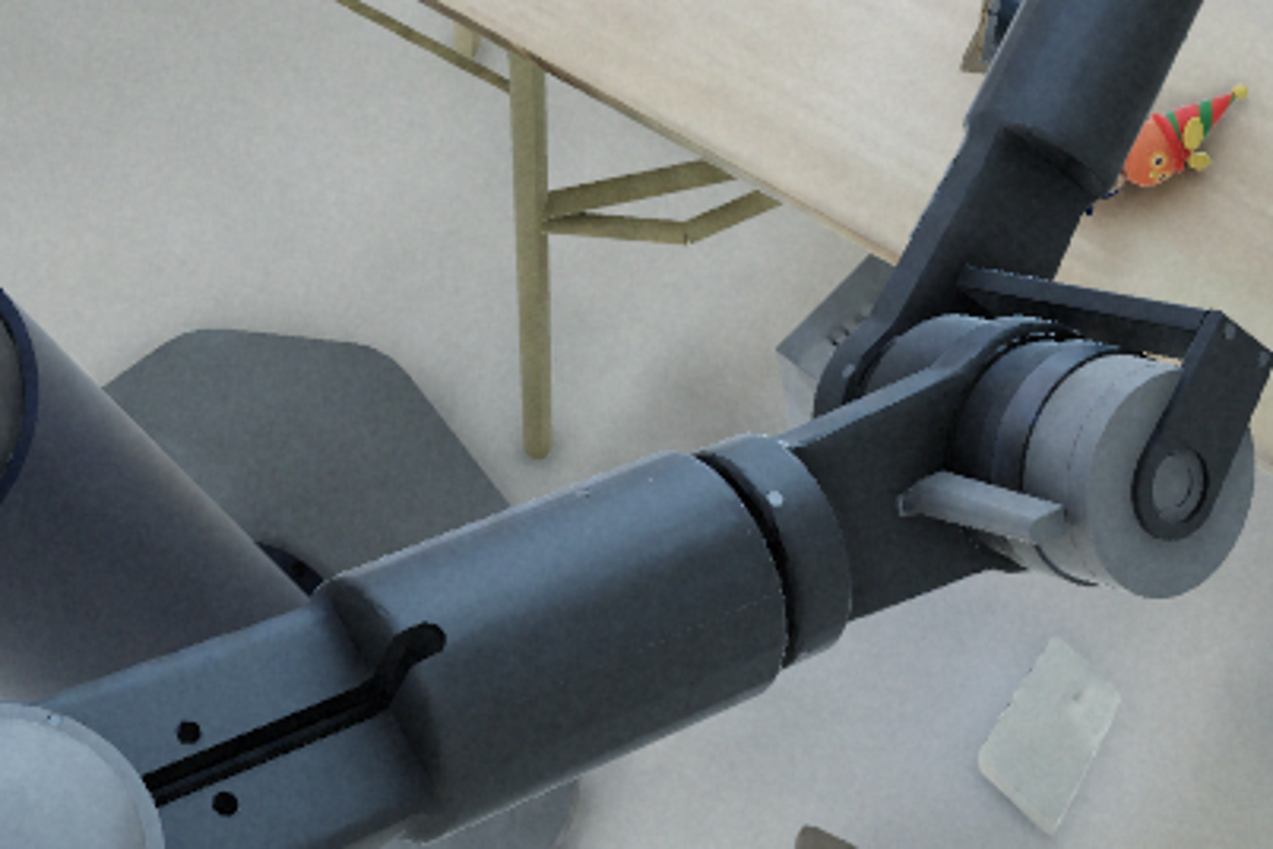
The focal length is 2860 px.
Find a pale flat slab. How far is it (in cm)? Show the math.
Location: (1071, 711)
Edge pixels: (1010, 801), (1093, 668)
Span in the image = √((1093 - 1010)² + (801 - 668)²) = 157 px
Real span ≈ 11.1 cm
Distance = focal length · real span / span in the image = 2860 · 11.1 / 157 = 202.2 cm
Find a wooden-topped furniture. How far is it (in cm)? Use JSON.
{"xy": [530, 229], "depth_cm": 186.3}
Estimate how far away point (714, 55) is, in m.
1.468
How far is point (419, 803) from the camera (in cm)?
80.9
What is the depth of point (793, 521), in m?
0.875
